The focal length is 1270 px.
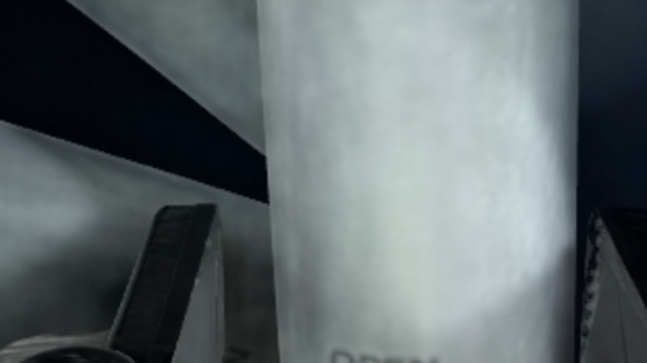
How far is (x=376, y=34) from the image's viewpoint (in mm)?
116

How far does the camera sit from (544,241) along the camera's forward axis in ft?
0.417

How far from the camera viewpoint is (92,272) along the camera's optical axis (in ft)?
0.466

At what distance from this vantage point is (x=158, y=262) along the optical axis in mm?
126

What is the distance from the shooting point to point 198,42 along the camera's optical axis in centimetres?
14.5

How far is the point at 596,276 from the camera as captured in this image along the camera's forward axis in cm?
13.7

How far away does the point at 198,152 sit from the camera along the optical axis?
0.176 m

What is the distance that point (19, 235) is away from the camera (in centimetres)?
13.8

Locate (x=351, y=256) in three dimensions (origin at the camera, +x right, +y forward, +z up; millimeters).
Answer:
(3, 125, -7)

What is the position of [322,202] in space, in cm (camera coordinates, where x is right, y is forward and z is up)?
(0.0, 12.5, -0.2)

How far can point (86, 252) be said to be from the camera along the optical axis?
5.58 inches

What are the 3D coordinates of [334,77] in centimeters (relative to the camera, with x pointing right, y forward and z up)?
(0.1, 12.0, 1.0)
